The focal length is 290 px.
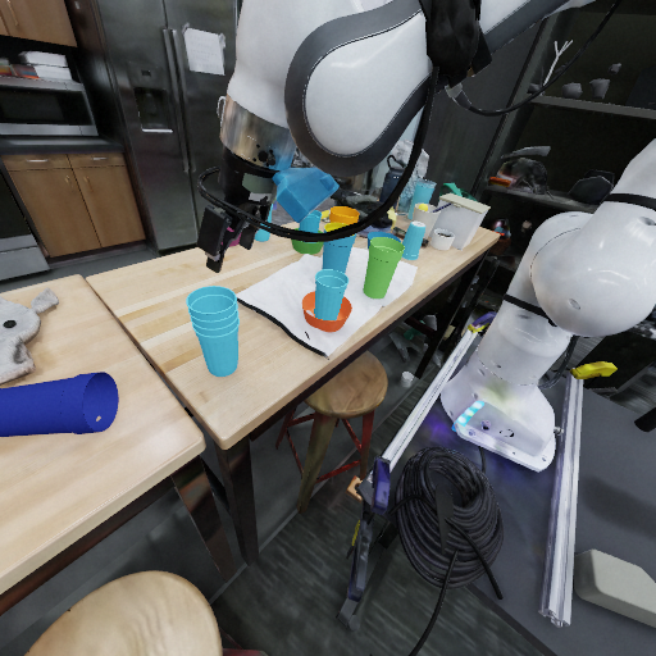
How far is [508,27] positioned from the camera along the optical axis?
19.6 cm

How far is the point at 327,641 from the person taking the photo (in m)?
1.010

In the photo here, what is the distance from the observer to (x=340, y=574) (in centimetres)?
115.2

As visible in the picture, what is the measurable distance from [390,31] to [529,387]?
0.525 metres

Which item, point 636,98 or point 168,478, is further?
point 636,98

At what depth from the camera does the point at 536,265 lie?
0.410m

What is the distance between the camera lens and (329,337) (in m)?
0.663

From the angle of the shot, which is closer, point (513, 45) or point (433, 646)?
point (433, 646)

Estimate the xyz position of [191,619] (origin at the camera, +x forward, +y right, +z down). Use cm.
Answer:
(52.3, -24.3, 51.9)

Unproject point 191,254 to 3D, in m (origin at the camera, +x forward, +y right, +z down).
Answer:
(0.874, -0.406, -0.219)

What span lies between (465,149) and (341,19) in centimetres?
176.0

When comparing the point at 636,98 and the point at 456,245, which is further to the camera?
the point at 636,98

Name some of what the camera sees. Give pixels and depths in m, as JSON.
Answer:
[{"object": "dark blue cup", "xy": [21, 409], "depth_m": 0.392}, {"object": "orange bowl", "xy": [342, 315], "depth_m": 0.728}, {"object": "stool", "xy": [361, 390], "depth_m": 0.979}, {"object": "grey block", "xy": [596, 578], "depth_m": 0.391}]

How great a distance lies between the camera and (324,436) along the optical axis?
1.021m

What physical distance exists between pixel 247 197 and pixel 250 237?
124mm

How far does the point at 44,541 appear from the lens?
0.345 meters

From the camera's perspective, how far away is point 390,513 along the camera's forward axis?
45.2 cm

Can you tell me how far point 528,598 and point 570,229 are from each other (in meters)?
0.506
